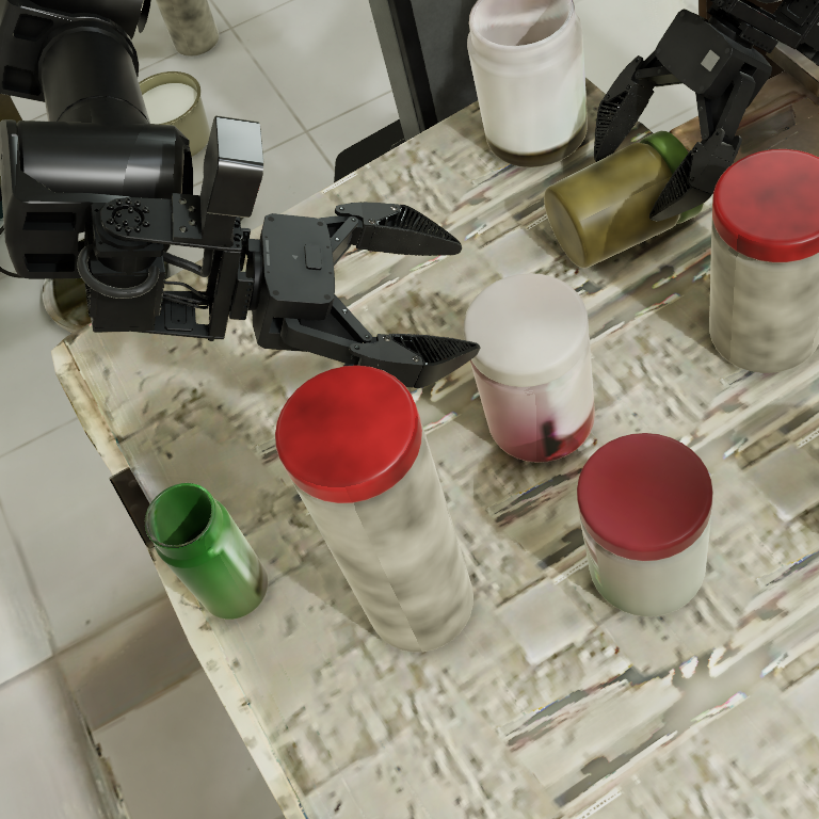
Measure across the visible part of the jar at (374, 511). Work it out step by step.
Real size ≈ 8.5 cm
Edge pixels: (318, 530), (442, 489)
Size in pixels = √((442 - 318)² + (530 - 489)²) = 131 px
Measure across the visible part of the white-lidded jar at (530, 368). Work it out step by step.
Real size ≈ 9.0 cm
Edge pixels: (475, 382), (590, 353)
Size in pixels = √((590 - 475)² + (382 - 353)²) = 119 px
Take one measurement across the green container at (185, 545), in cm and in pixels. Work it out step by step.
Real size ≈ 5.8 cm
Edge pixels: (178, 577), (236, 525)
Size in pixels = √((236 - 178)² + (577 - 525)²) = 78 px
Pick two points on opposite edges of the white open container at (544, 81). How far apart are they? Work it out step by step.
Real size ≈ 10.2 cm
Edge pixels: (475, 85), (585, 79)
Size in pixels = √((585 - 475)² + (85 - 79)²) = 110 px
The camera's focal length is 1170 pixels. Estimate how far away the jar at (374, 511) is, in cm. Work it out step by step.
Distance from the camera = focal length · real size / size in pixels = 1170 · 8.5 / 131 = 75.9 cm
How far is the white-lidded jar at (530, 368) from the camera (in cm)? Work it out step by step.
Distance from the camera = focal length · real size / size in pixels = 1170 · 9.0 / 119 = 88.5 cm
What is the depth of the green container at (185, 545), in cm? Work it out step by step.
Distance from the camera = focal length · real size / size in pixels = 1170 · 5.8 / 78 = 87.0 cm
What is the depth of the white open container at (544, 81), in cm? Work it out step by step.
Distance from the camera = focal length · real size / size in pixels = 1170 · 10.2 / 110 = 108.5 cm
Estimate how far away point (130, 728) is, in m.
1.727
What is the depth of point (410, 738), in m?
0.866
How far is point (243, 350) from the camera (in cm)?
109.2
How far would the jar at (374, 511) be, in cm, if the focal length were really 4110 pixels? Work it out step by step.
Distance from the camera = focal length · real size / size in pixels = 4110 · 8.5 / 131 = 266.7 cm
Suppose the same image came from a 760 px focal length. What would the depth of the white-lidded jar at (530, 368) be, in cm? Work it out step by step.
Distance from the camera = focal length · real size / size in pixels = 760 · 9.0 / 119 = 57.5 cm
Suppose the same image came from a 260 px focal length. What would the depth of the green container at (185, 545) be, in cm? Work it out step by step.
Distance from the camera = focal length · real size / size in pixels = 260 · 5.8 / 78 = 19.3 cm
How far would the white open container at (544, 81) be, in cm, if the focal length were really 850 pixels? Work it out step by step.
Distance from the camera = focal length · real size / size in pixels = 850 · 10.2 / 110 = 78.8 cm
